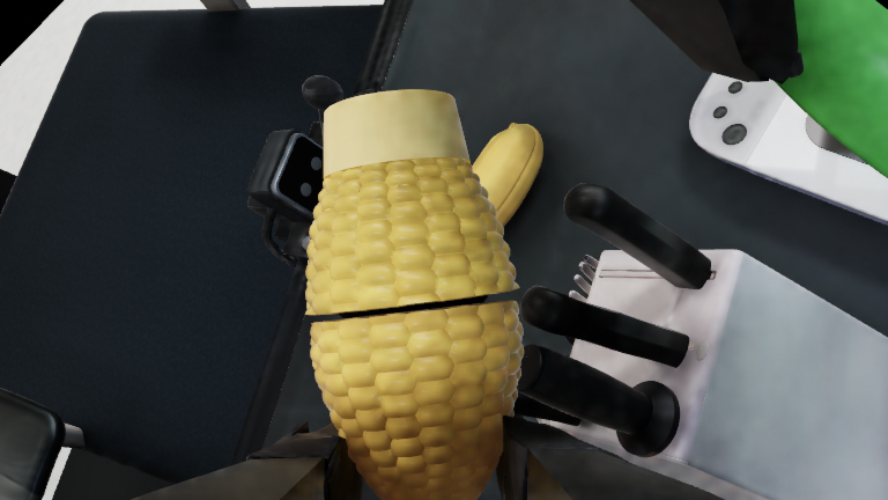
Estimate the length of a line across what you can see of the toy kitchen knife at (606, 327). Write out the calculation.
True size ≈ 1.1 cm
Opposite edges: (600, 345), (612, 310)
Size in pixels = √((612 - 600)² + (345 - 310)²) = 37 px
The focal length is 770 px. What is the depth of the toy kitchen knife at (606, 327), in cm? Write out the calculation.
Distance = focal length × true size / size in pixels = 770 × 1.1 / 37 = 22.9 cm
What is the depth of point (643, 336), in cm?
23.0
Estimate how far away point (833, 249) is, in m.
0.357
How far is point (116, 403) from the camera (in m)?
0.808
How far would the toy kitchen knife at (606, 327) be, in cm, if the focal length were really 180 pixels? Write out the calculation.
Distance = focal length × true size / size in pixels = 180 × 1.1 / 37 = 5.4 cm
